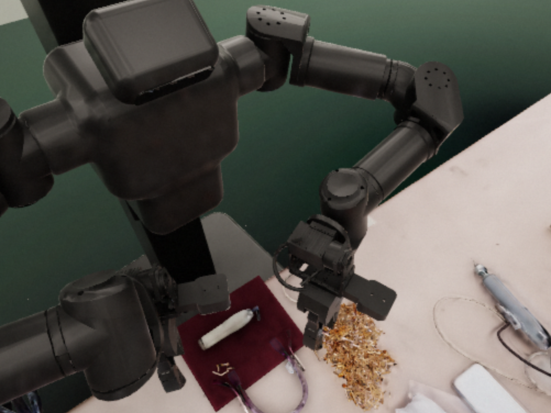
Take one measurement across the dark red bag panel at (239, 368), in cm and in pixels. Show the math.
Actual span ≈ 22.0 cm
Opposite edges: (203, 392), (300, 330)
Span in pixels = √((300 − 203)² + (392 − 330)²) = 115 px
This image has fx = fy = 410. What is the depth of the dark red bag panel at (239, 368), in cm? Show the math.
Distance = focal length × actual span ÷ span in pixels = 410 × 22.0 ÷ 115 = 78.4 cm
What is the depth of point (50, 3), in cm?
63.2
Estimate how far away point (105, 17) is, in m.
0.482
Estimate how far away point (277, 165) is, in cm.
230.2
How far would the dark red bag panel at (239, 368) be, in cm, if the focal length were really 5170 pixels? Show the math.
Distance = focal length × actual span ÷ span in pixels = 5170 × 22.0 ÷ 115 = 989.0 cm
